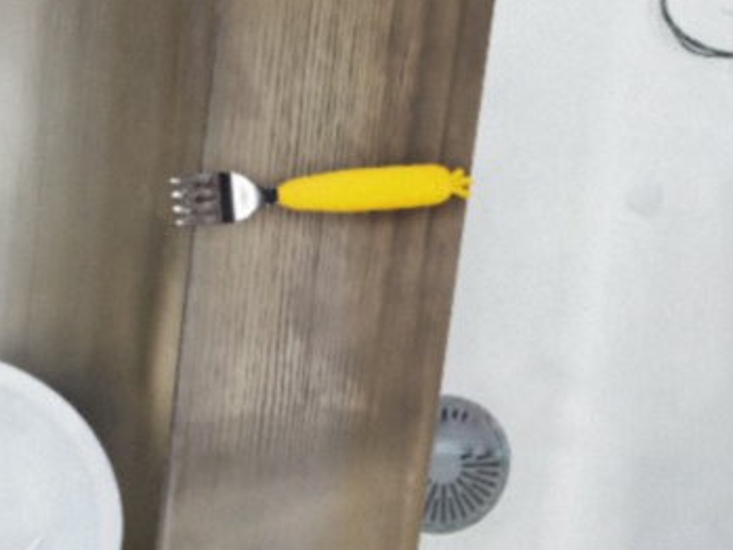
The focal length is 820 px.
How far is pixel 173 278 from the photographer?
0.546 metres

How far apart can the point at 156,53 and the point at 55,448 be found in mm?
264

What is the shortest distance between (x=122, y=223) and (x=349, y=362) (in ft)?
0.655

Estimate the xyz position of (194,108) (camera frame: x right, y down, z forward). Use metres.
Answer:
(-0.113, -0.108, 0.546)

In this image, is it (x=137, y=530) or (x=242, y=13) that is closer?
(x=242, y=13)

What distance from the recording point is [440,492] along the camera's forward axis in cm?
130.2

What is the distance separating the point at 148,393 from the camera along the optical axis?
545 millimetres

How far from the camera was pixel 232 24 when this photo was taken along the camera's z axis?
0.421 m

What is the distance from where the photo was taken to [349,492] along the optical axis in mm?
438

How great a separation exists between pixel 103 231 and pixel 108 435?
135 mm

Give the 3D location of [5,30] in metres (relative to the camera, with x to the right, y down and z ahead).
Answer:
(-0.227, -0.152, 0.527)

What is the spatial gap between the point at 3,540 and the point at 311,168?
1.069ft

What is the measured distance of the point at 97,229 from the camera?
0.538 meters

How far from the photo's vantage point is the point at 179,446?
0.421 metres

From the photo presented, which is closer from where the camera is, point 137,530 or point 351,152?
point 351,152

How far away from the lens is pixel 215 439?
42.4 centimetres

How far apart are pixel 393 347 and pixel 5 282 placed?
10.45 inches

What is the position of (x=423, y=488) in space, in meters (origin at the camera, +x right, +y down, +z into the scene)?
(0.031, 0.118, 0.445)

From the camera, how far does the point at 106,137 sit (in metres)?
0.538

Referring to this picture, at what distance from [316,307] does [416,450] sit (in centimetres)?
9.6
